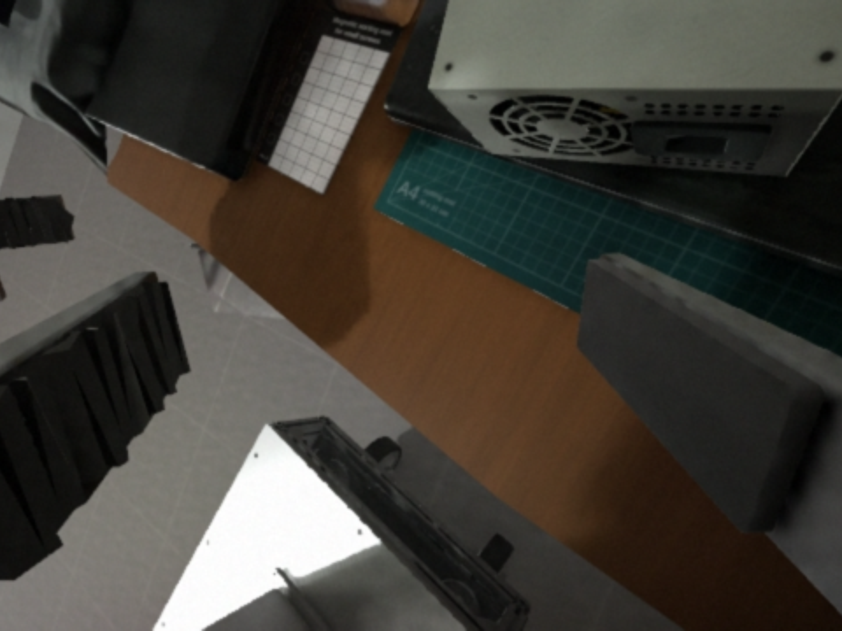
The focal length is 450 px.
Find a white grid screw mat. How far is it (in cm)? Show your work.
Pixel: (311, 135)
Opposite edges: (287, 176), (360, 17)
Apparent size = √((360 − 287)² + (176 − 17)²) = 175 px
True size ≈ 15.0 cm
Distance = focal length × true size / apparent size = 450 × 15.0 / 175 = 38.6 cm
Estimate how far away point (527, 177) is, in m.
0.303
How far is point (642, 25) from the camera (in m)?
0.171
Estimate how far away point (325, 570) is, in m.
0.712
